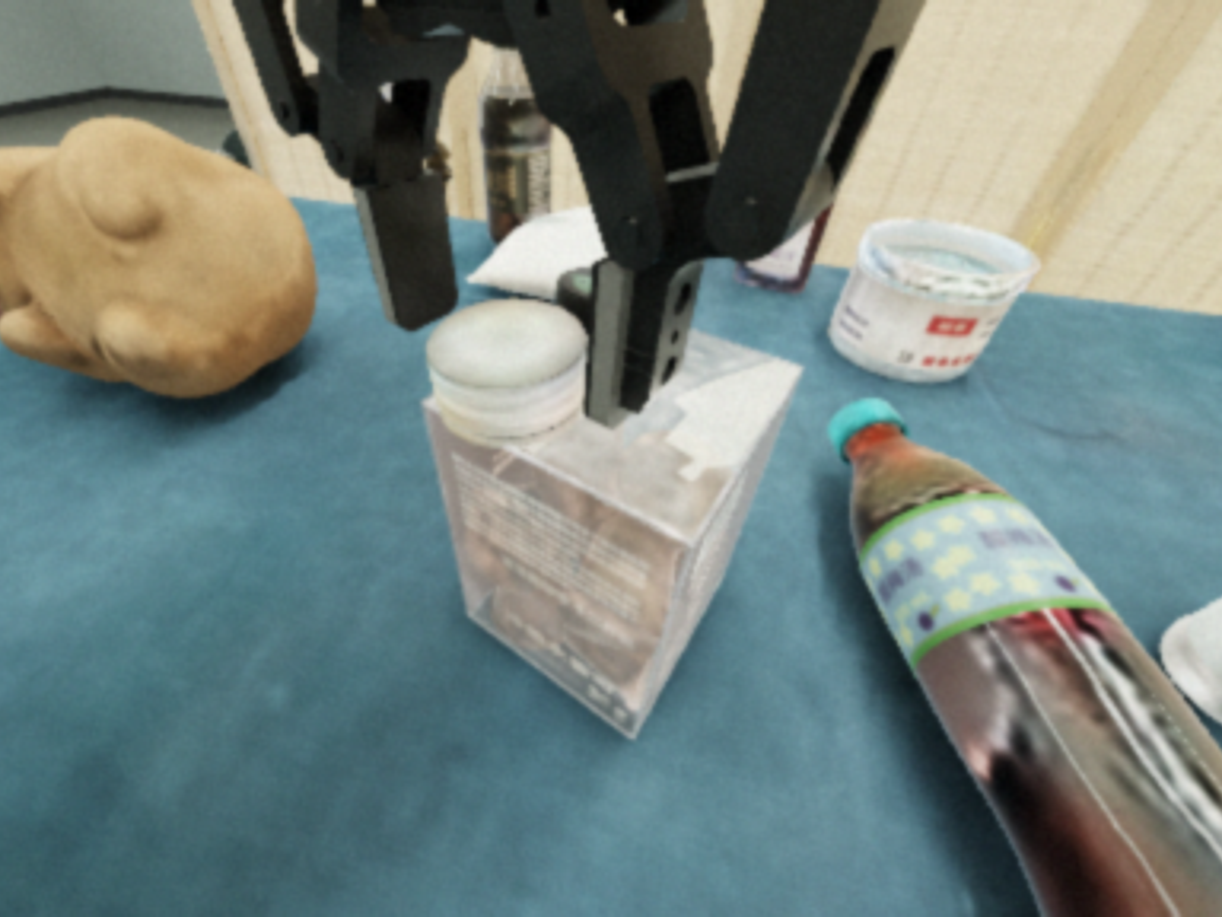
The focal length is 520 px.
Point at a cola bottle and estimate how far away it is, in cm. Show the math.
Location: (988, 667)
Opposite edges: (979, 786), (1142, 649)
Size in pixels = sqrt((1142 - 979)^2 + (786 - 649)^2) = 213 px
Actual size ≈ 6.0 cm
Distance from the camera = focal length * actual size / size in pixels = 520 * 6.0 / 213 = 14.6 cm
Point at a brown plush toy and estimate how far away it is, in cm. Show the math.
Location: (14, 249)
Opposite edges: (79, 372), (150, 124)
Size in pixels = sqrt((150 - 79)^2 + (372 - 124)^2) = 258 px
Actual size ≈ 14.0 cm
Distance from the camera = focal length * actual size / size in pixels = 520 * 14.0 / 258 = 28.2 cm
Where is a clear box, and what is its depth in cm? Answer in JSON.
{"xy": [653, 530], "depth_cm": 11.2}
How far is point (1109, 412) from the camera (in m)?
0.330
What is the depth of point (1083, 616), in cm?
15.4
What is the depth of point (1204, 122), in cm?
65.9
